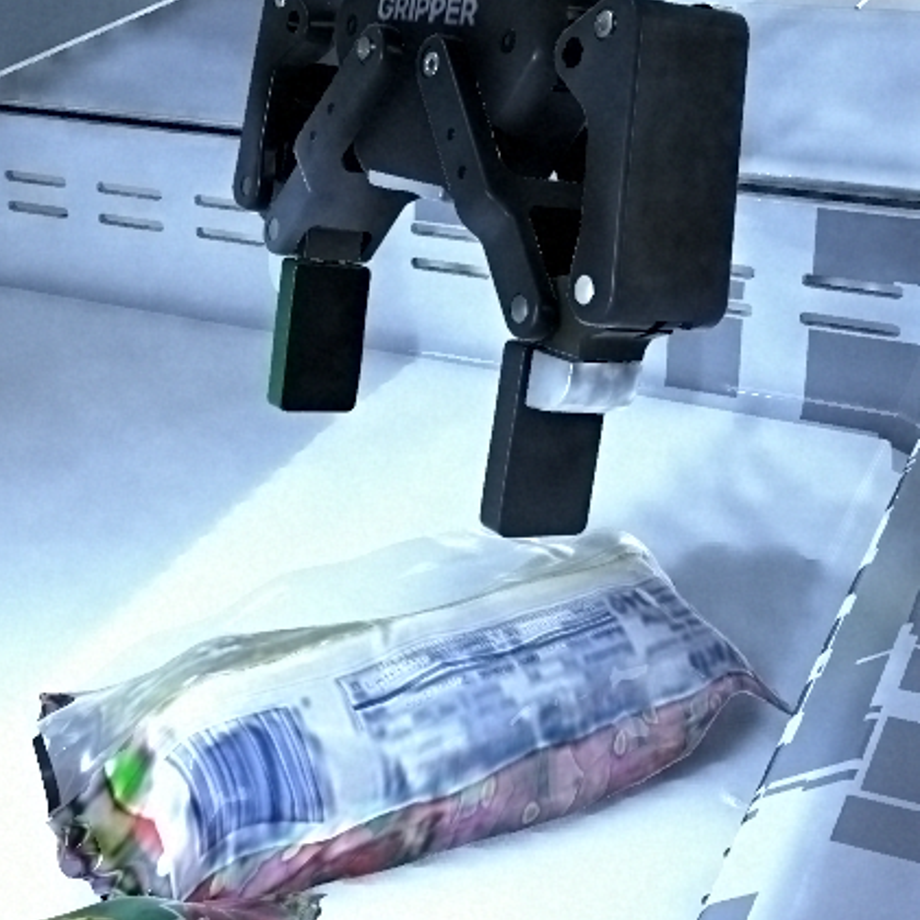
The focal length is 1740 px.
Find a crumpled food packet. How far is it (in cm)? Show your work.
Position in the image: (418, 656)
Endpoints: (48, 806), (698, 614)
Span in pixels = √((698 - 48)² + (806 - 614)²) = 678 px
Actual span ≈ 15.3 cm
Depth = focal length · actual span / span in pixels = 1740 · 15.3 / 678 = 39.3 cm
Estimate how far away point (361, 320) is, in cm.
42.2
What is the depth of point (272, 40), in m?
0.421
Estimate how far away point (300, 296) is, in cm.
41.3
